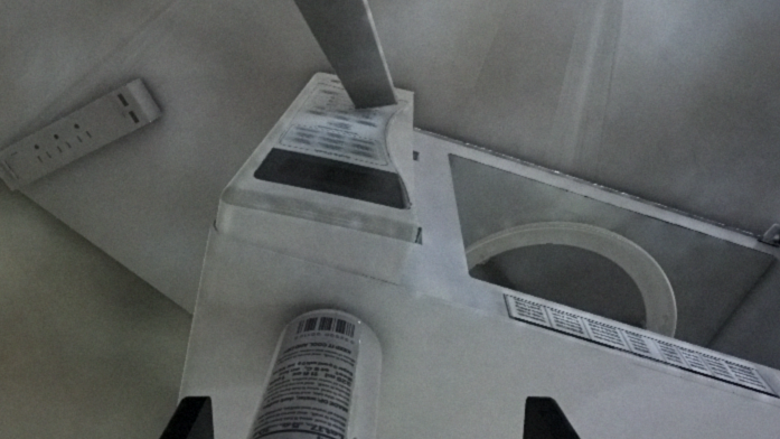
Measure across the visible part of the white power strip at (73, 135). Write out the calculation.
Real size ≈ 4.2 cm
Endpoints: (65, 117), (83, 155)
Apparent size = √((83 − 65)² + (155 − 117)²) = 42 px
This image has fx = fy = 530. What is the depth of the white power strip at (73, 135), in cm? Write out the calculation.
Depth = focal length × real size / apparent size = 530 × 4.2 / 42 = 53.0 cm
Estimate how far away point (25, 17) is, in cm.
53.3
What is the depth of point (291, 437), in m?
0.203
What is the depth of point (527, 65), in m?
0.510
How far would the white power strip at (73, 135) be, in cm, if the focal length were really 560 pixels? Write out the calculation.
Depth = focal length × real size / apparent size = 560 × 4.2 / 42 = 56.0 cm
